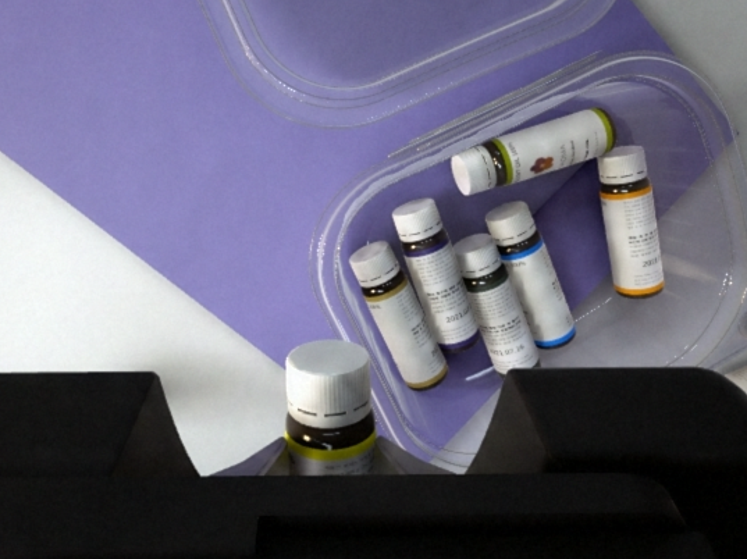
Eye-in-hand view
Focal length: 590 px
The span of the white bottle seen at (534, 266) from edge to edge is 2.1cm.
